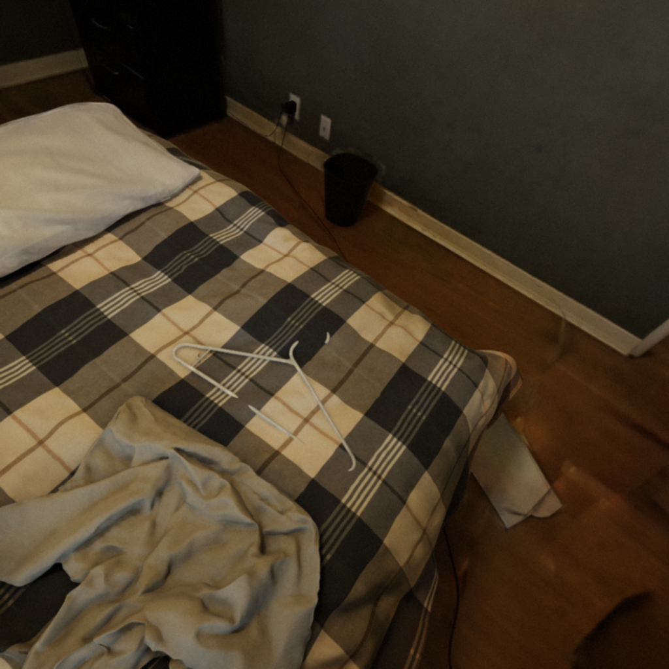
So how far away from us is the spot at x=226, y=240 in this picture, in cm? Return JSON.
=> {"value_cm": 102.3}
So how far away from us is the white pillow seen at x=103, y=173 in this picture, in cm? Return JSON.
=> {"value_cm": 97.9}
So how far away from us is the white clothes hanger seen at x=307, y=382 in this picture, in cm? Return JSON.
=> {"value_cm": 81.8}
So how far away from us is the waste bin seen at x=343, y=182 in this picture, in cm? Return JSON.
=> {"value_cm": 187.0}
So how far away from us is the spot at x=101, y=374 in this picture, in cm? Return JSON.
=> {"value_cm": 78.8}
